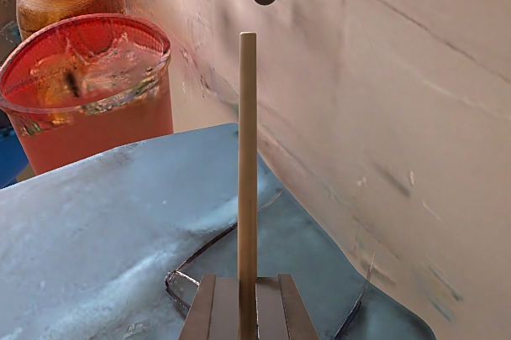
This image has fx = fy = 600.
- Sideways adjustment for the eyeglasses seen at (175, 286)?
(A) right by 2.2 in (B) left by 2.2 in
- (B) left by 2.2 in
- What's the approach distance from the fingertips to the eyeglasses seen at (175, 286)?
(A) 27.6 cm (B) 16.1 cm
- (A) 27.6 cm
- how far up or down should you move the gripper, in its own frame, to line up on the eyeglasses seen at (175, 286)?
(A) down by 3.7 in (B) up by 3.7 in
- (A) down by 3.7 in
